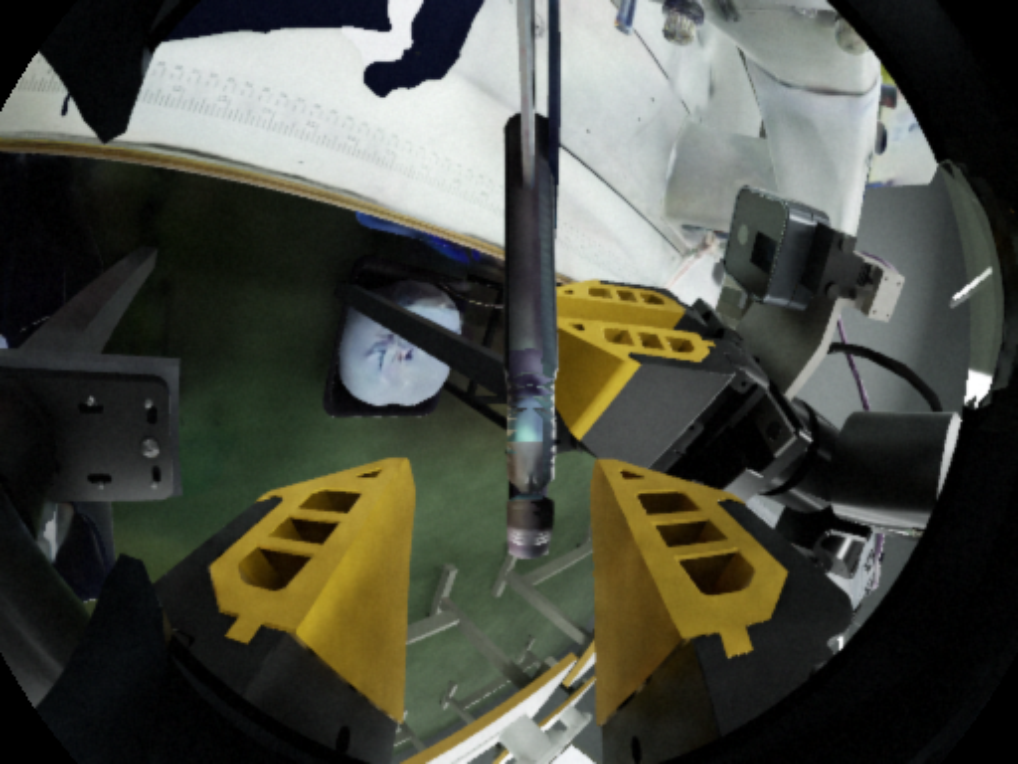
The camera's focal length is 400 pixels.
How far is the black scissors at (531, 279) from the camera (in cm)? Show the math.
Physical size ≈ 1.2 cm
Endpoints: (505, 279), (556, 279)
Size in pixels = 556 - 505 = 51 px
Depth = focal length * physical size / size in pixels = 400 * 1.2 / 51 = 9.4 cm
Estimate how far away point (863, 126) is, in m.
0.14
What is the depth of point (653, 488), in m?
0.07
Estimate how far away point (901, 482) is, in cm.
10.1
